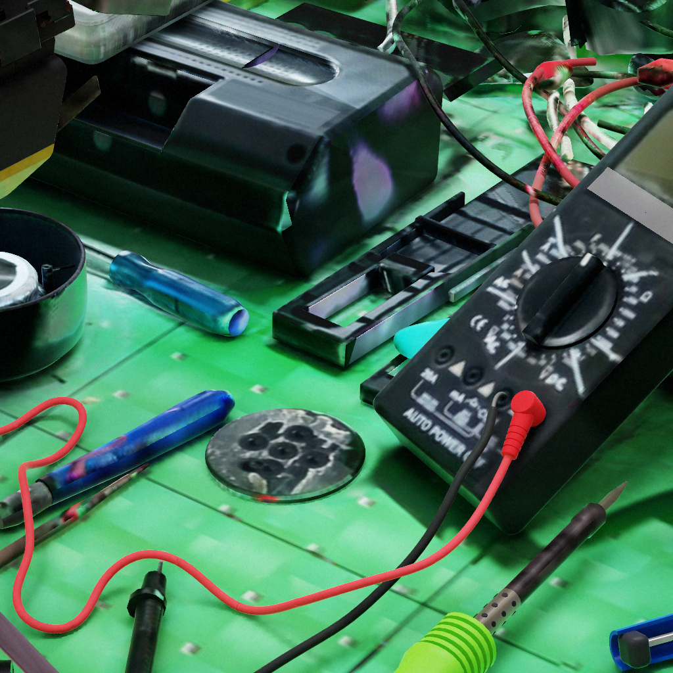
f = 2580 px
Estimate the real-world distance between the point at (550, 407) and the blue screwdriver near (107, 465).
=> 192 mm
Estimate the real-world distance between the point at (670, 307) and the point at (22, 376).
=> 304 mm
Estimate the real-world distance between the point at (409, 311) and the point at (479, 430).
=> 146 mm
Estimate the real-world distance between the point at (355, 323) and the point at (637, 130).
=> 162 mm
